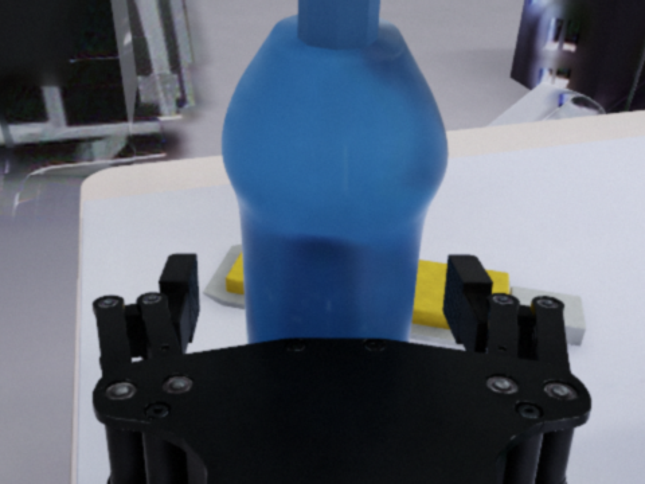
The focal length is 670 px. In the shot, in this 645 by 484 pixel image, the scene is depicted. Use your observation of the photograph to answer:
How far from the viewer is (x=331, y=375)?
0.417ft

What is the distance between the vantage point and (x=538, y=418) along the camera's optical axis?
117mm

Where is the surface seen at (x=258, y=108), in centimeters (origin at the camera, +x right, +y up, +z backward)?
(-1.4, 2.9, -14.5)

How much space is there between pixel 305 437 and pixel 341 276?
48 mm

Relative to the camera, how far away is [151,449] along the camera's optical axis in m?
0.116

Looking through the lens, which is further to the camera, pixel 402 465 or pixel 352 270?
pixel 352 270

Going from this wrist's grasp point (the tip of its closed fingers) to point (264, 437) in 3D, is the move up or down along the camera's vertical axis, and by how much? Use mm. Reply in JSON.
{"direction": "down", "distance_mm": 20}

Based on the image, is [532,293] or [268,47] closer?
[268,47]

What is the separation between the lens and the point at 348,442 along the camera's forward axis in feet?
0.359

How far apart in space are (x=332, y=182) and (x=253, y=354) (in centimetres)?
3.8

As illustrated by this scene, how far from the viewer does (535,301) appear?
16.5 cm

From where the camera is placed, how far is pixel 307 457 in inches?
4.17

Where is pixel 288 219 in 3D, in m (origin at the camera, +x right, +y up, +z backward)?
(-0.007, 0.005, -0.142)

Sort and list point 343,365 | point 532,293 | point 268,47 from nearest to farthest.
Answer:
1. point 343,365
2. point 268,47
3. point 532,293

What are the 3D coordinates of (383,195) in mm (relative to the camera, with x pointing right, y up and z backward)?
(12, 9, -138)

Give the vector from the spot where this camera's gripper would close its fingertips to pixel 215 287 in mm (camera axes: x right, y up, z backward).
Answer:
(-55, -11, -155)

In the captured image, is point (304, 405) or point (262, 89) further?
point (262, 89)

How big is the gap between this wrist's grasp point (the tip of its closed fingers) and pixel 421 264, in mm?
169

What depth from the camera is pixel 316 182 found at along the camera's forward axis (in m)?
0.137

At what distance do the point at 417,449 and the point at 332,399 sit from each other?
0.018 m

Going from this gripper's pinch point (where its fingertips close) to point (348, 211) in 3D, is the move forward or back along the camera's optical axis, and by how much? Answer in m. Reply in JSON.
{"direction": "back", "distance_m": 0.051}

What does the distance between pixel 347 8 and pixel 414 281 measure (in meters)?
0.066

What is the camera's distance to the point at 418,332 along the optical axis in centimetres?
31.9

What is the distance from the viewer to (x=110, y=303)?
0.158 meters

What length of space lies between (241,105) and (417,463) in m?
0.087

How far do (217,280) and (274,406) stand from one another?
0.237m

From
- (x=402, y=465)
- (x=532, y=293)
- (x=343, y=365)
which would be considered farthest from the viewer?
(x=532, y=293)
